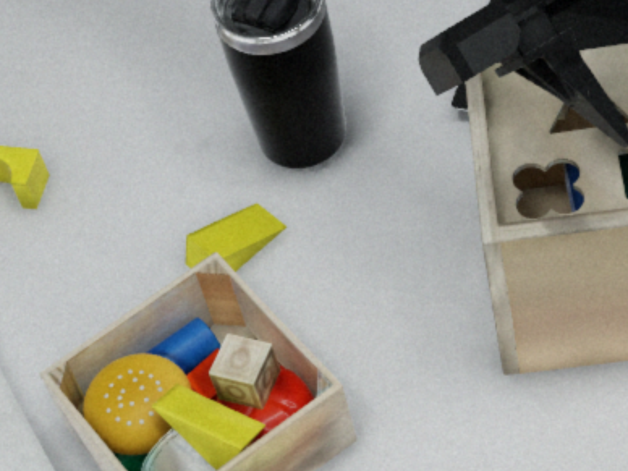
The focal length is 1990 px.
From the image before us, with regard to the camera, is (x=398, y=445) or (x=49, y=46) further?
(x=49, y=46)

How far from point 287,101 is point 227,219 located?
9.3cm

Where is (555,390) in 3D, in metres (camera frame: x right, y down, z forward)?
(0.146, 0.094, 1.205)

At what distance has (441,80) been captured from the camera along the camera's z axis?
1.023m

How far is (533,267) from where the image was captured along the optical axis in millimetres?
1123

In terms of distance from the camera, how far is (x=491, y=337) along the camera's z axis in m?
1.234

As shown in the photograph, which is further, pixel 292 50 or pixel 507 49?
pixel 292 50

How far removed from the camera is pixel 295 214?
4.310 ft

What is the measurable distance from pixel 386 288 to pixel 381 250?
31mm

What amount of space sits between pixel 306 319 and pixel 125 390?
0.137 metres

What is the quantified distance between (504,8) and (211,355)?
33.0 centimetres

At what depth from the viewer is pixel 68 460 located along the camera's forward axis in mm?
1232

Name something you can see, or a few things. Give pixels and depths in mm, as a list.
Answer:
- black tumbler (306, 96): 1266 mm
- wooden box (233, 306): 1246 mm
- yellow triangle block (219, 237): 1289 mm

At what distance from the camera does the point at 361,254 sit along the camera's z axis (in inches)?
50.64

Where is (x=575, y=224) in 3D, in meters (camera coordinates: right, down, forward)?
(0.144, -0.006, 1.098)

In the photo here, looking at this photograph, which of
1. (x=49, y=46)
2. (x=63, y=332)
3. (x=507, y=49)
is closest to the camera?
(x=507, y=49)

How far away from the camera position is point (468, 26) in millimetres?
996

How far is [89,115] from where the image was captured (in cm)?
139.2
